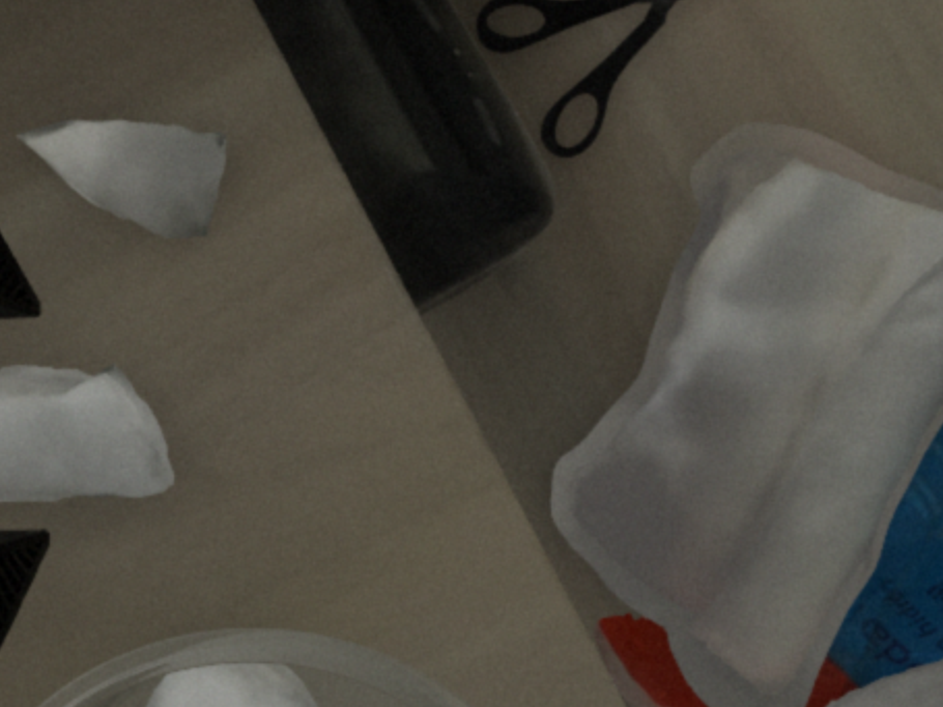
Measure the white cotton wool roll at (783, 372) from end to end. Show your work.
Physical size: about 25.4 cm
Edge pixels: (650, 619), (893, 172)
Apparent size = sqrt((893 - 650)^2 + (619 - 172)^2) = 509 px
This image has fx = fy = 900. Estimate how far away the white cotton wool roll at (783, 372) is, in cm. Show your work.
Depth = focal length * physical size / apparent size = 900 * 25.4 / 509 = 44.9 cm
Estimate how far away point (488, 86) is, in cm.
39.8
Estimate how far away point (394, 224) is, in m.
0.395
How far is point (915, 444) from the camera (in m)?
0.426
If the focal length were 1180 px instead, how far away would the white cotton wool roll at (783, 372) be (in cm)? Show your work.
Depth = focal length * physical size / apparent size = 1180 * 25.4 / 509 = 58.9 cm
